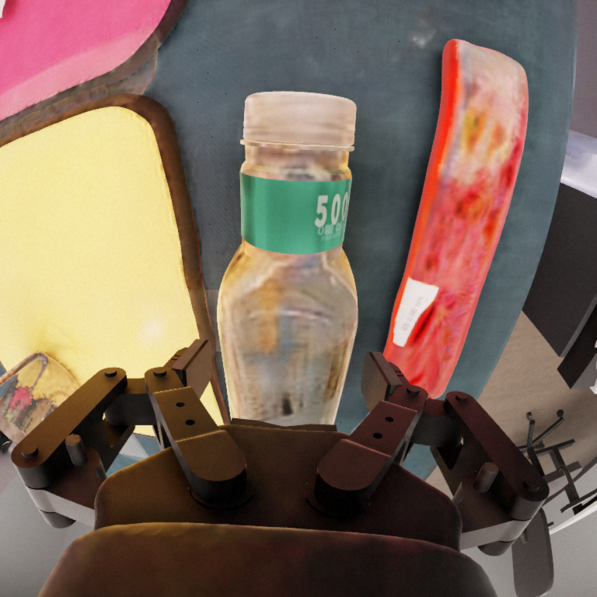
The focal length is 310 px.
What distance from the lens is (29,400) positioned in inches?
6.74

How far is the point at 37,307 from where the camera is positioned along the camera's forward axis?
0.182m

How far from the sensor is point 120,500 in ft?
0.151

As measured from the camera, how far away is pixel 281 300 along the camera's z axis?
4.28 inches

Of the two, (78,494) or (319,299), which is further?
(319,299)

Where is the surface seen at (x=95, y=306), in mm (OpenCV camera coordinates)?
(-140, 6, 179)

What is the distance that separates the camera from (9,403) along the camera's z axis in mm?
158

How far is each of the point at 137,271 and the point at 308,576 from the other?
17.8 cm

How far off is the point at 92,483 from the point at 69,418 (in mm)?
22

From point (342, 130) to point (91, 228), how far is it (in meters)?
0.150

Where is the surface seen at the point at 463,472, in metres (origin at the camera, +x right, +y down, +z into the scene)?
(0.052, 0.055, 0.076)

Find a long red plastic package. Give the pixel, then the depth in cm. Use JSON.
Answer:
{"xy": [428, 284], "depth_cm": 14.8}

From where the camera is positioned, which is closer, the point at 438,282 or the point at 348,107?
the point at 348,107

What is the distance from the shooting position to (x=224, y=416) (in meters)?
0.234

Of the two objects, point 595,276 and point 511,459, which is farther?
point 595,276

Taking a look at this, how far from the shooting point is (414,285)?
0.150 m

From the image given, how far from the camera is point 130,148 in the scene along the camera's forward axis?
12.4 cm

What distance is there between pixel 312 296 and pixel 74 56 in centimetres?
17.6
